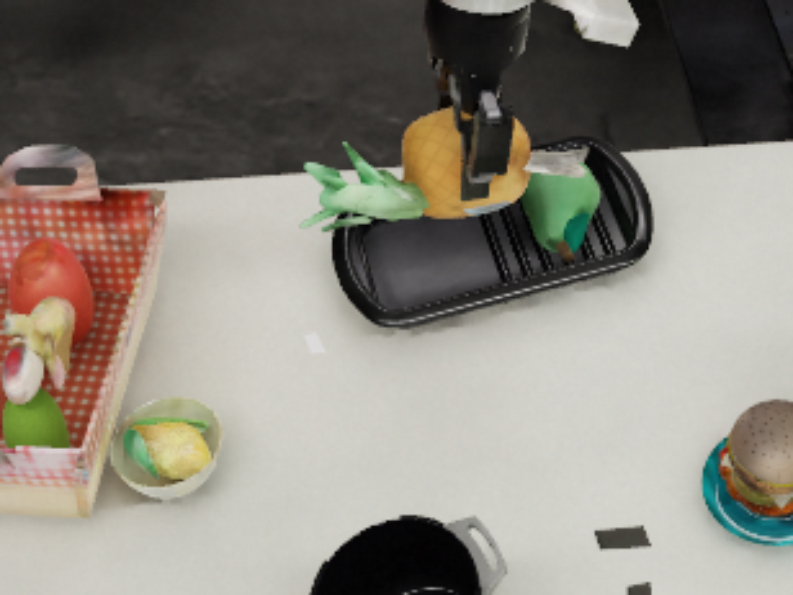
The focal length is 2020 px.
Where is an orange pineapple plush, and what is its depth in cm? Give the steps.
Location: (420, 150)
Endpoints: (435, 111), (446, 218)
Apparent span = √((446 − 435)² + (218 − 111)²) = 108 px
Physical span ≈ 8.0 cm
Distance = focal length × physical span / apparent span = 2020 × 8.0 / 108 = 149.6 cm
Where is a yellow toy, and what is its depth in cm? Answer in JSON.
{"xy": [173, 444], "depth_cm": 146.5}
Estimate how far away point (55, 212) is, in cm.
160.4
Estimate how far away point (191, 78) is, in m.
2.957
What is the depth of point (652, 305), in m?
1.592
